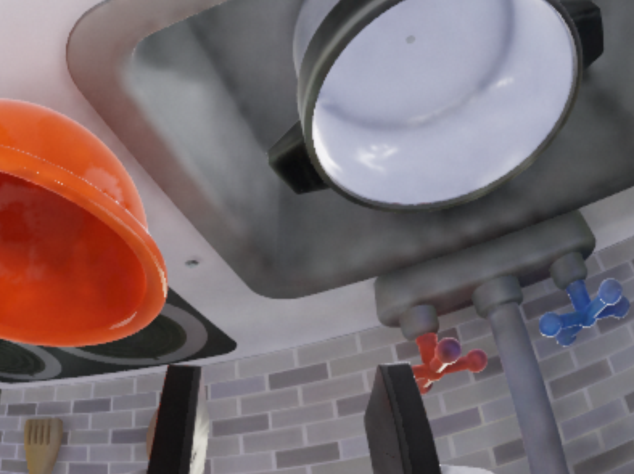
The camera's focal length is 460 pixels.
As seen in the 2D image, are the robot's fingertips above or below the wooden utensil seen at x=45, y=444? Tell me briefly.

In the 2D image, the robot's fingertips are above the wooden utensil seen at x=45, y=444.

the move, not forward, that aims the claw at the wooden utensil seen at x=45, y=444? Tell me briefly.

Approximately 7.3 in left and 10.1 in down.

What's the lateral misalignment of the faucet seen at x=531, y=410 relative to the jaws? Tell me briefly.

Maybe 4.8 in right.

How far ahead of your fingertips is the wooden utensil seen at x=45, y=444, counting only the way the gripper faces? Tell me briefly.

Roughly 5.0 in.

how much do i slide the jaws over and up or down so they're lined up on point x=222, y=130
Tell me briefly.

Approximately 0.9 in left and 0.5 in up.

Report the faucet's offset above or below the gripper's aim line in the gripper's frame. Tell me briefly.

3.5 in down in the tool frame.

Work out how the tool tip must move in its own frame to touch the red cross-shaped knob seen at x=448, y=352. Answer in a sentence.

In the end effector's own frame, reaching the red cross-shaped knob seen at x=448, y=352 takes a move of 3.1 in right, 2.8 in down and 2.9 in forward.

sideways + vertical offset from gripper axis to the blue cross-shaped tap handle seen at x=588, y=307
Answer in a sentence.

In the gripper frame, pointing the fingers straight at the blue cross-shaped tap handle seen at x=588, y=307 calls for a shift of 6.3 in right and 2.3 in down.

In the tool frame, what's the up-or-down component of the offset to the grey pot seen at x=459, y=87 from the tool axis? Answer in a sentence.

You need 1.0 in up.

